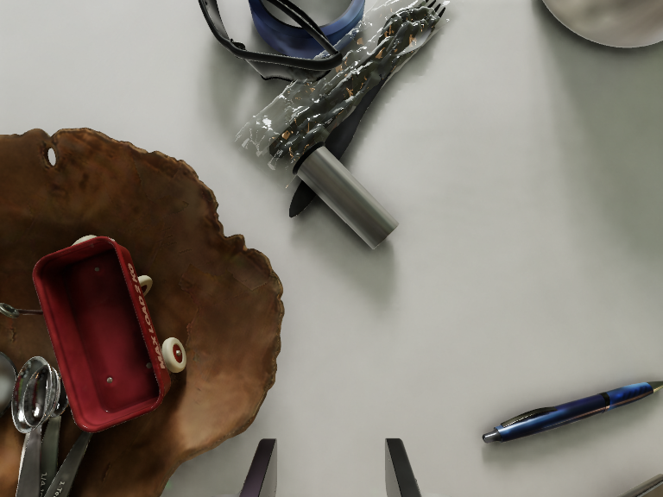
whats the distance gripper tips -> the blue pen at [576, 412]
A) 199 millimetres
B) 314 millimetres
A
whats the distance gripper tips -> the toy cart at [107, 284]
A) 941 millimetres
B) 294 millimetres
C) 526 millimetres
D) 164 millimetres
D
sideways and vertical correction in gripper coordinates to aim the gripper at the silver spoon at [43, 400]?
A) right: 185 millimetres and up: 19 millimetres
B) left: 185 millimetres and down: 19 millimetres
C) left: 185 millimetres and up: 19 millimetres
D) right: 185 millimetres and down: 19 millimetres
B
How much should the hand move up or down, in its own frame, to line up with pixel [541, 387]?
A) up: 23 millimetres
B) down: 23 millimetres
B
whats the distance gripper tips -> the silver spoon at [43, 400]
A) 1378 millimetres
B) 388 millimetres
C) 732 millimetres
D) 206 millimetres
D
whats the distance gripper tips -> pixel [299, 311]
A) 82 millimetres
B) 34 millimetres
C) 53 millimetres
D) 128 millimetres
D
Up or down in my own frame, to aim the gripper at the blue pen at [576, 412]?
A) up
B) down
B
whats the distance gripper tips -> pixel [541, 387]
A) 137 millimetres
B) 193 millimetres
B
